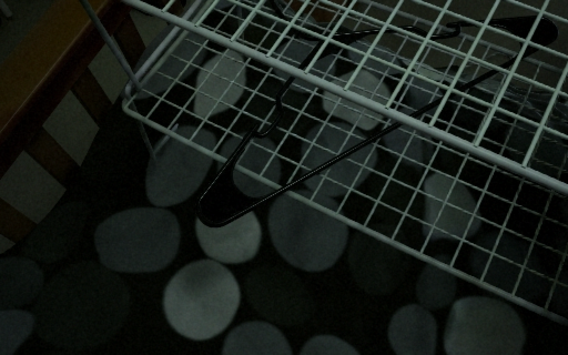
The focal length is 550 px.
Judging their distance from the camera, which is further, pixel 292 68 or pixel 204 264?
pixel 204 264

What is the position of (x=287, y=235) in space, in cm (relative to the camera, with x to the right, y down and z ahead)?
(0.5, 7.1, 66.3)

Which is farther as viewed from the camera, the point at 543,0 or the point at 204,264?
the point at 543,0

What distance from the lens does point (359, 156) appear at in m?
0.686

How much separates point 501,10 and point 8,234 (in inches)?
63.54

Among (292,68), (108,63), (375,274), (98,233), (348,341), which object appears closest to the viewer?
(292,68)

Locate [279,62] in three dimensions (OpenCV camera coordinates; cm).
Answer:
(-0.3, -7.0, 33.5)

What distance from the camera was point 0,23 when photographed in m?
1.898

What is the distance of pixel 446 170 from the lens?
2.238 feet

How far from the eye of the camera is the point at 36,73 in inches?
24.70

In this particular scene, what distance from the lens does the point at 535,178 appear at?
0.294m

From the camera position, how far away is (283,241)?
660 mm

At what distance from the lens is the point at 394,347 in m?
0.604

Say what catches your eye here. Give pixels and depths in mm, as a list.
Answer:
- white wire shelf rack (415, 252): 473 mm
- black hanger (235, 204): 493 mm

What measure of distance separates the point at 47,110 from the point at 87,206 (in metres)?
0.137

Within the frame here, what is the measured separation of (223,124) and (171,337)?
27.6 cm

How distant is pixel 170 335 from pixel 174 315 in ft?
0.075

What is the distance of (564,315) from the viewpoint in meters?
0.602
